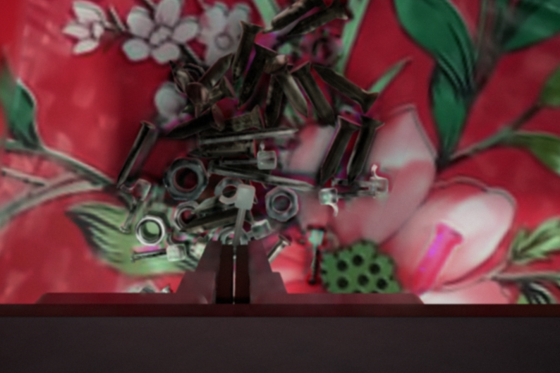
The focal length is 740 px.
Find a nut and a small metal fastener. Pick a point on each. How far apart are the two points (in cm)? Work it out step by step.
Nut: pixel (170, 177), depth ≈ 22.8 cm
Small metal fastener: pixel (137, 189), depth ≈ 23.0 cm
Offset in the image plane ≈ 1.1 cm
Depth offset = 23.0 - 22.8 = 0.2 cm
Distance = √(offset in the image plane² + depth offset²) = √(1.1² + 0.2²) = 1.1 cm
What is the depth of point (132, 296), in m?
0.112
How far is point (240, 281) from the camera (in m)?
0.159
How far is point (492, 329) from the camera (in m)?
0.089
